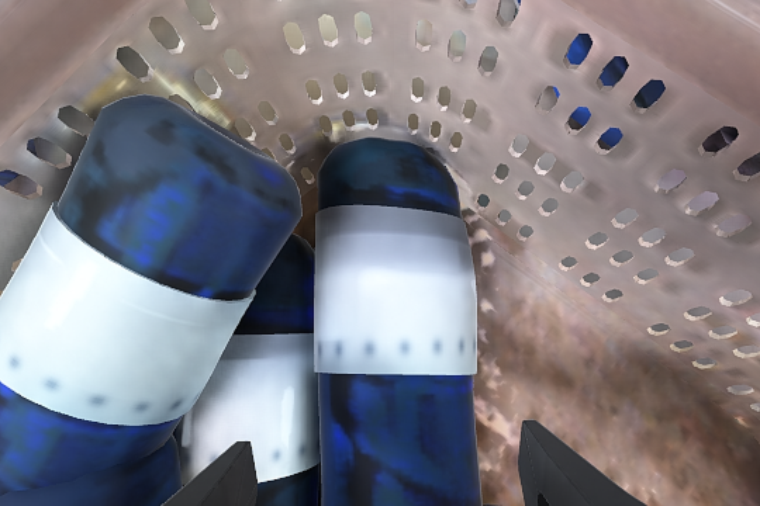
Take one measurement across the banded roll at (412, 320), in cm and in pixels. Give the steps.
True span ≈ 4.7 cm
Edges: (314, 324), (476, 319)
Apparent span = √((476 - 314)² + (324 - 319)²) = 162 px
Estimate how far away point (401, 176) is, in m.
0.147
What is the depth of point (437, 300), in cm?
13.6
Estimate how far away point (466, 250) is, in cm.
15.2
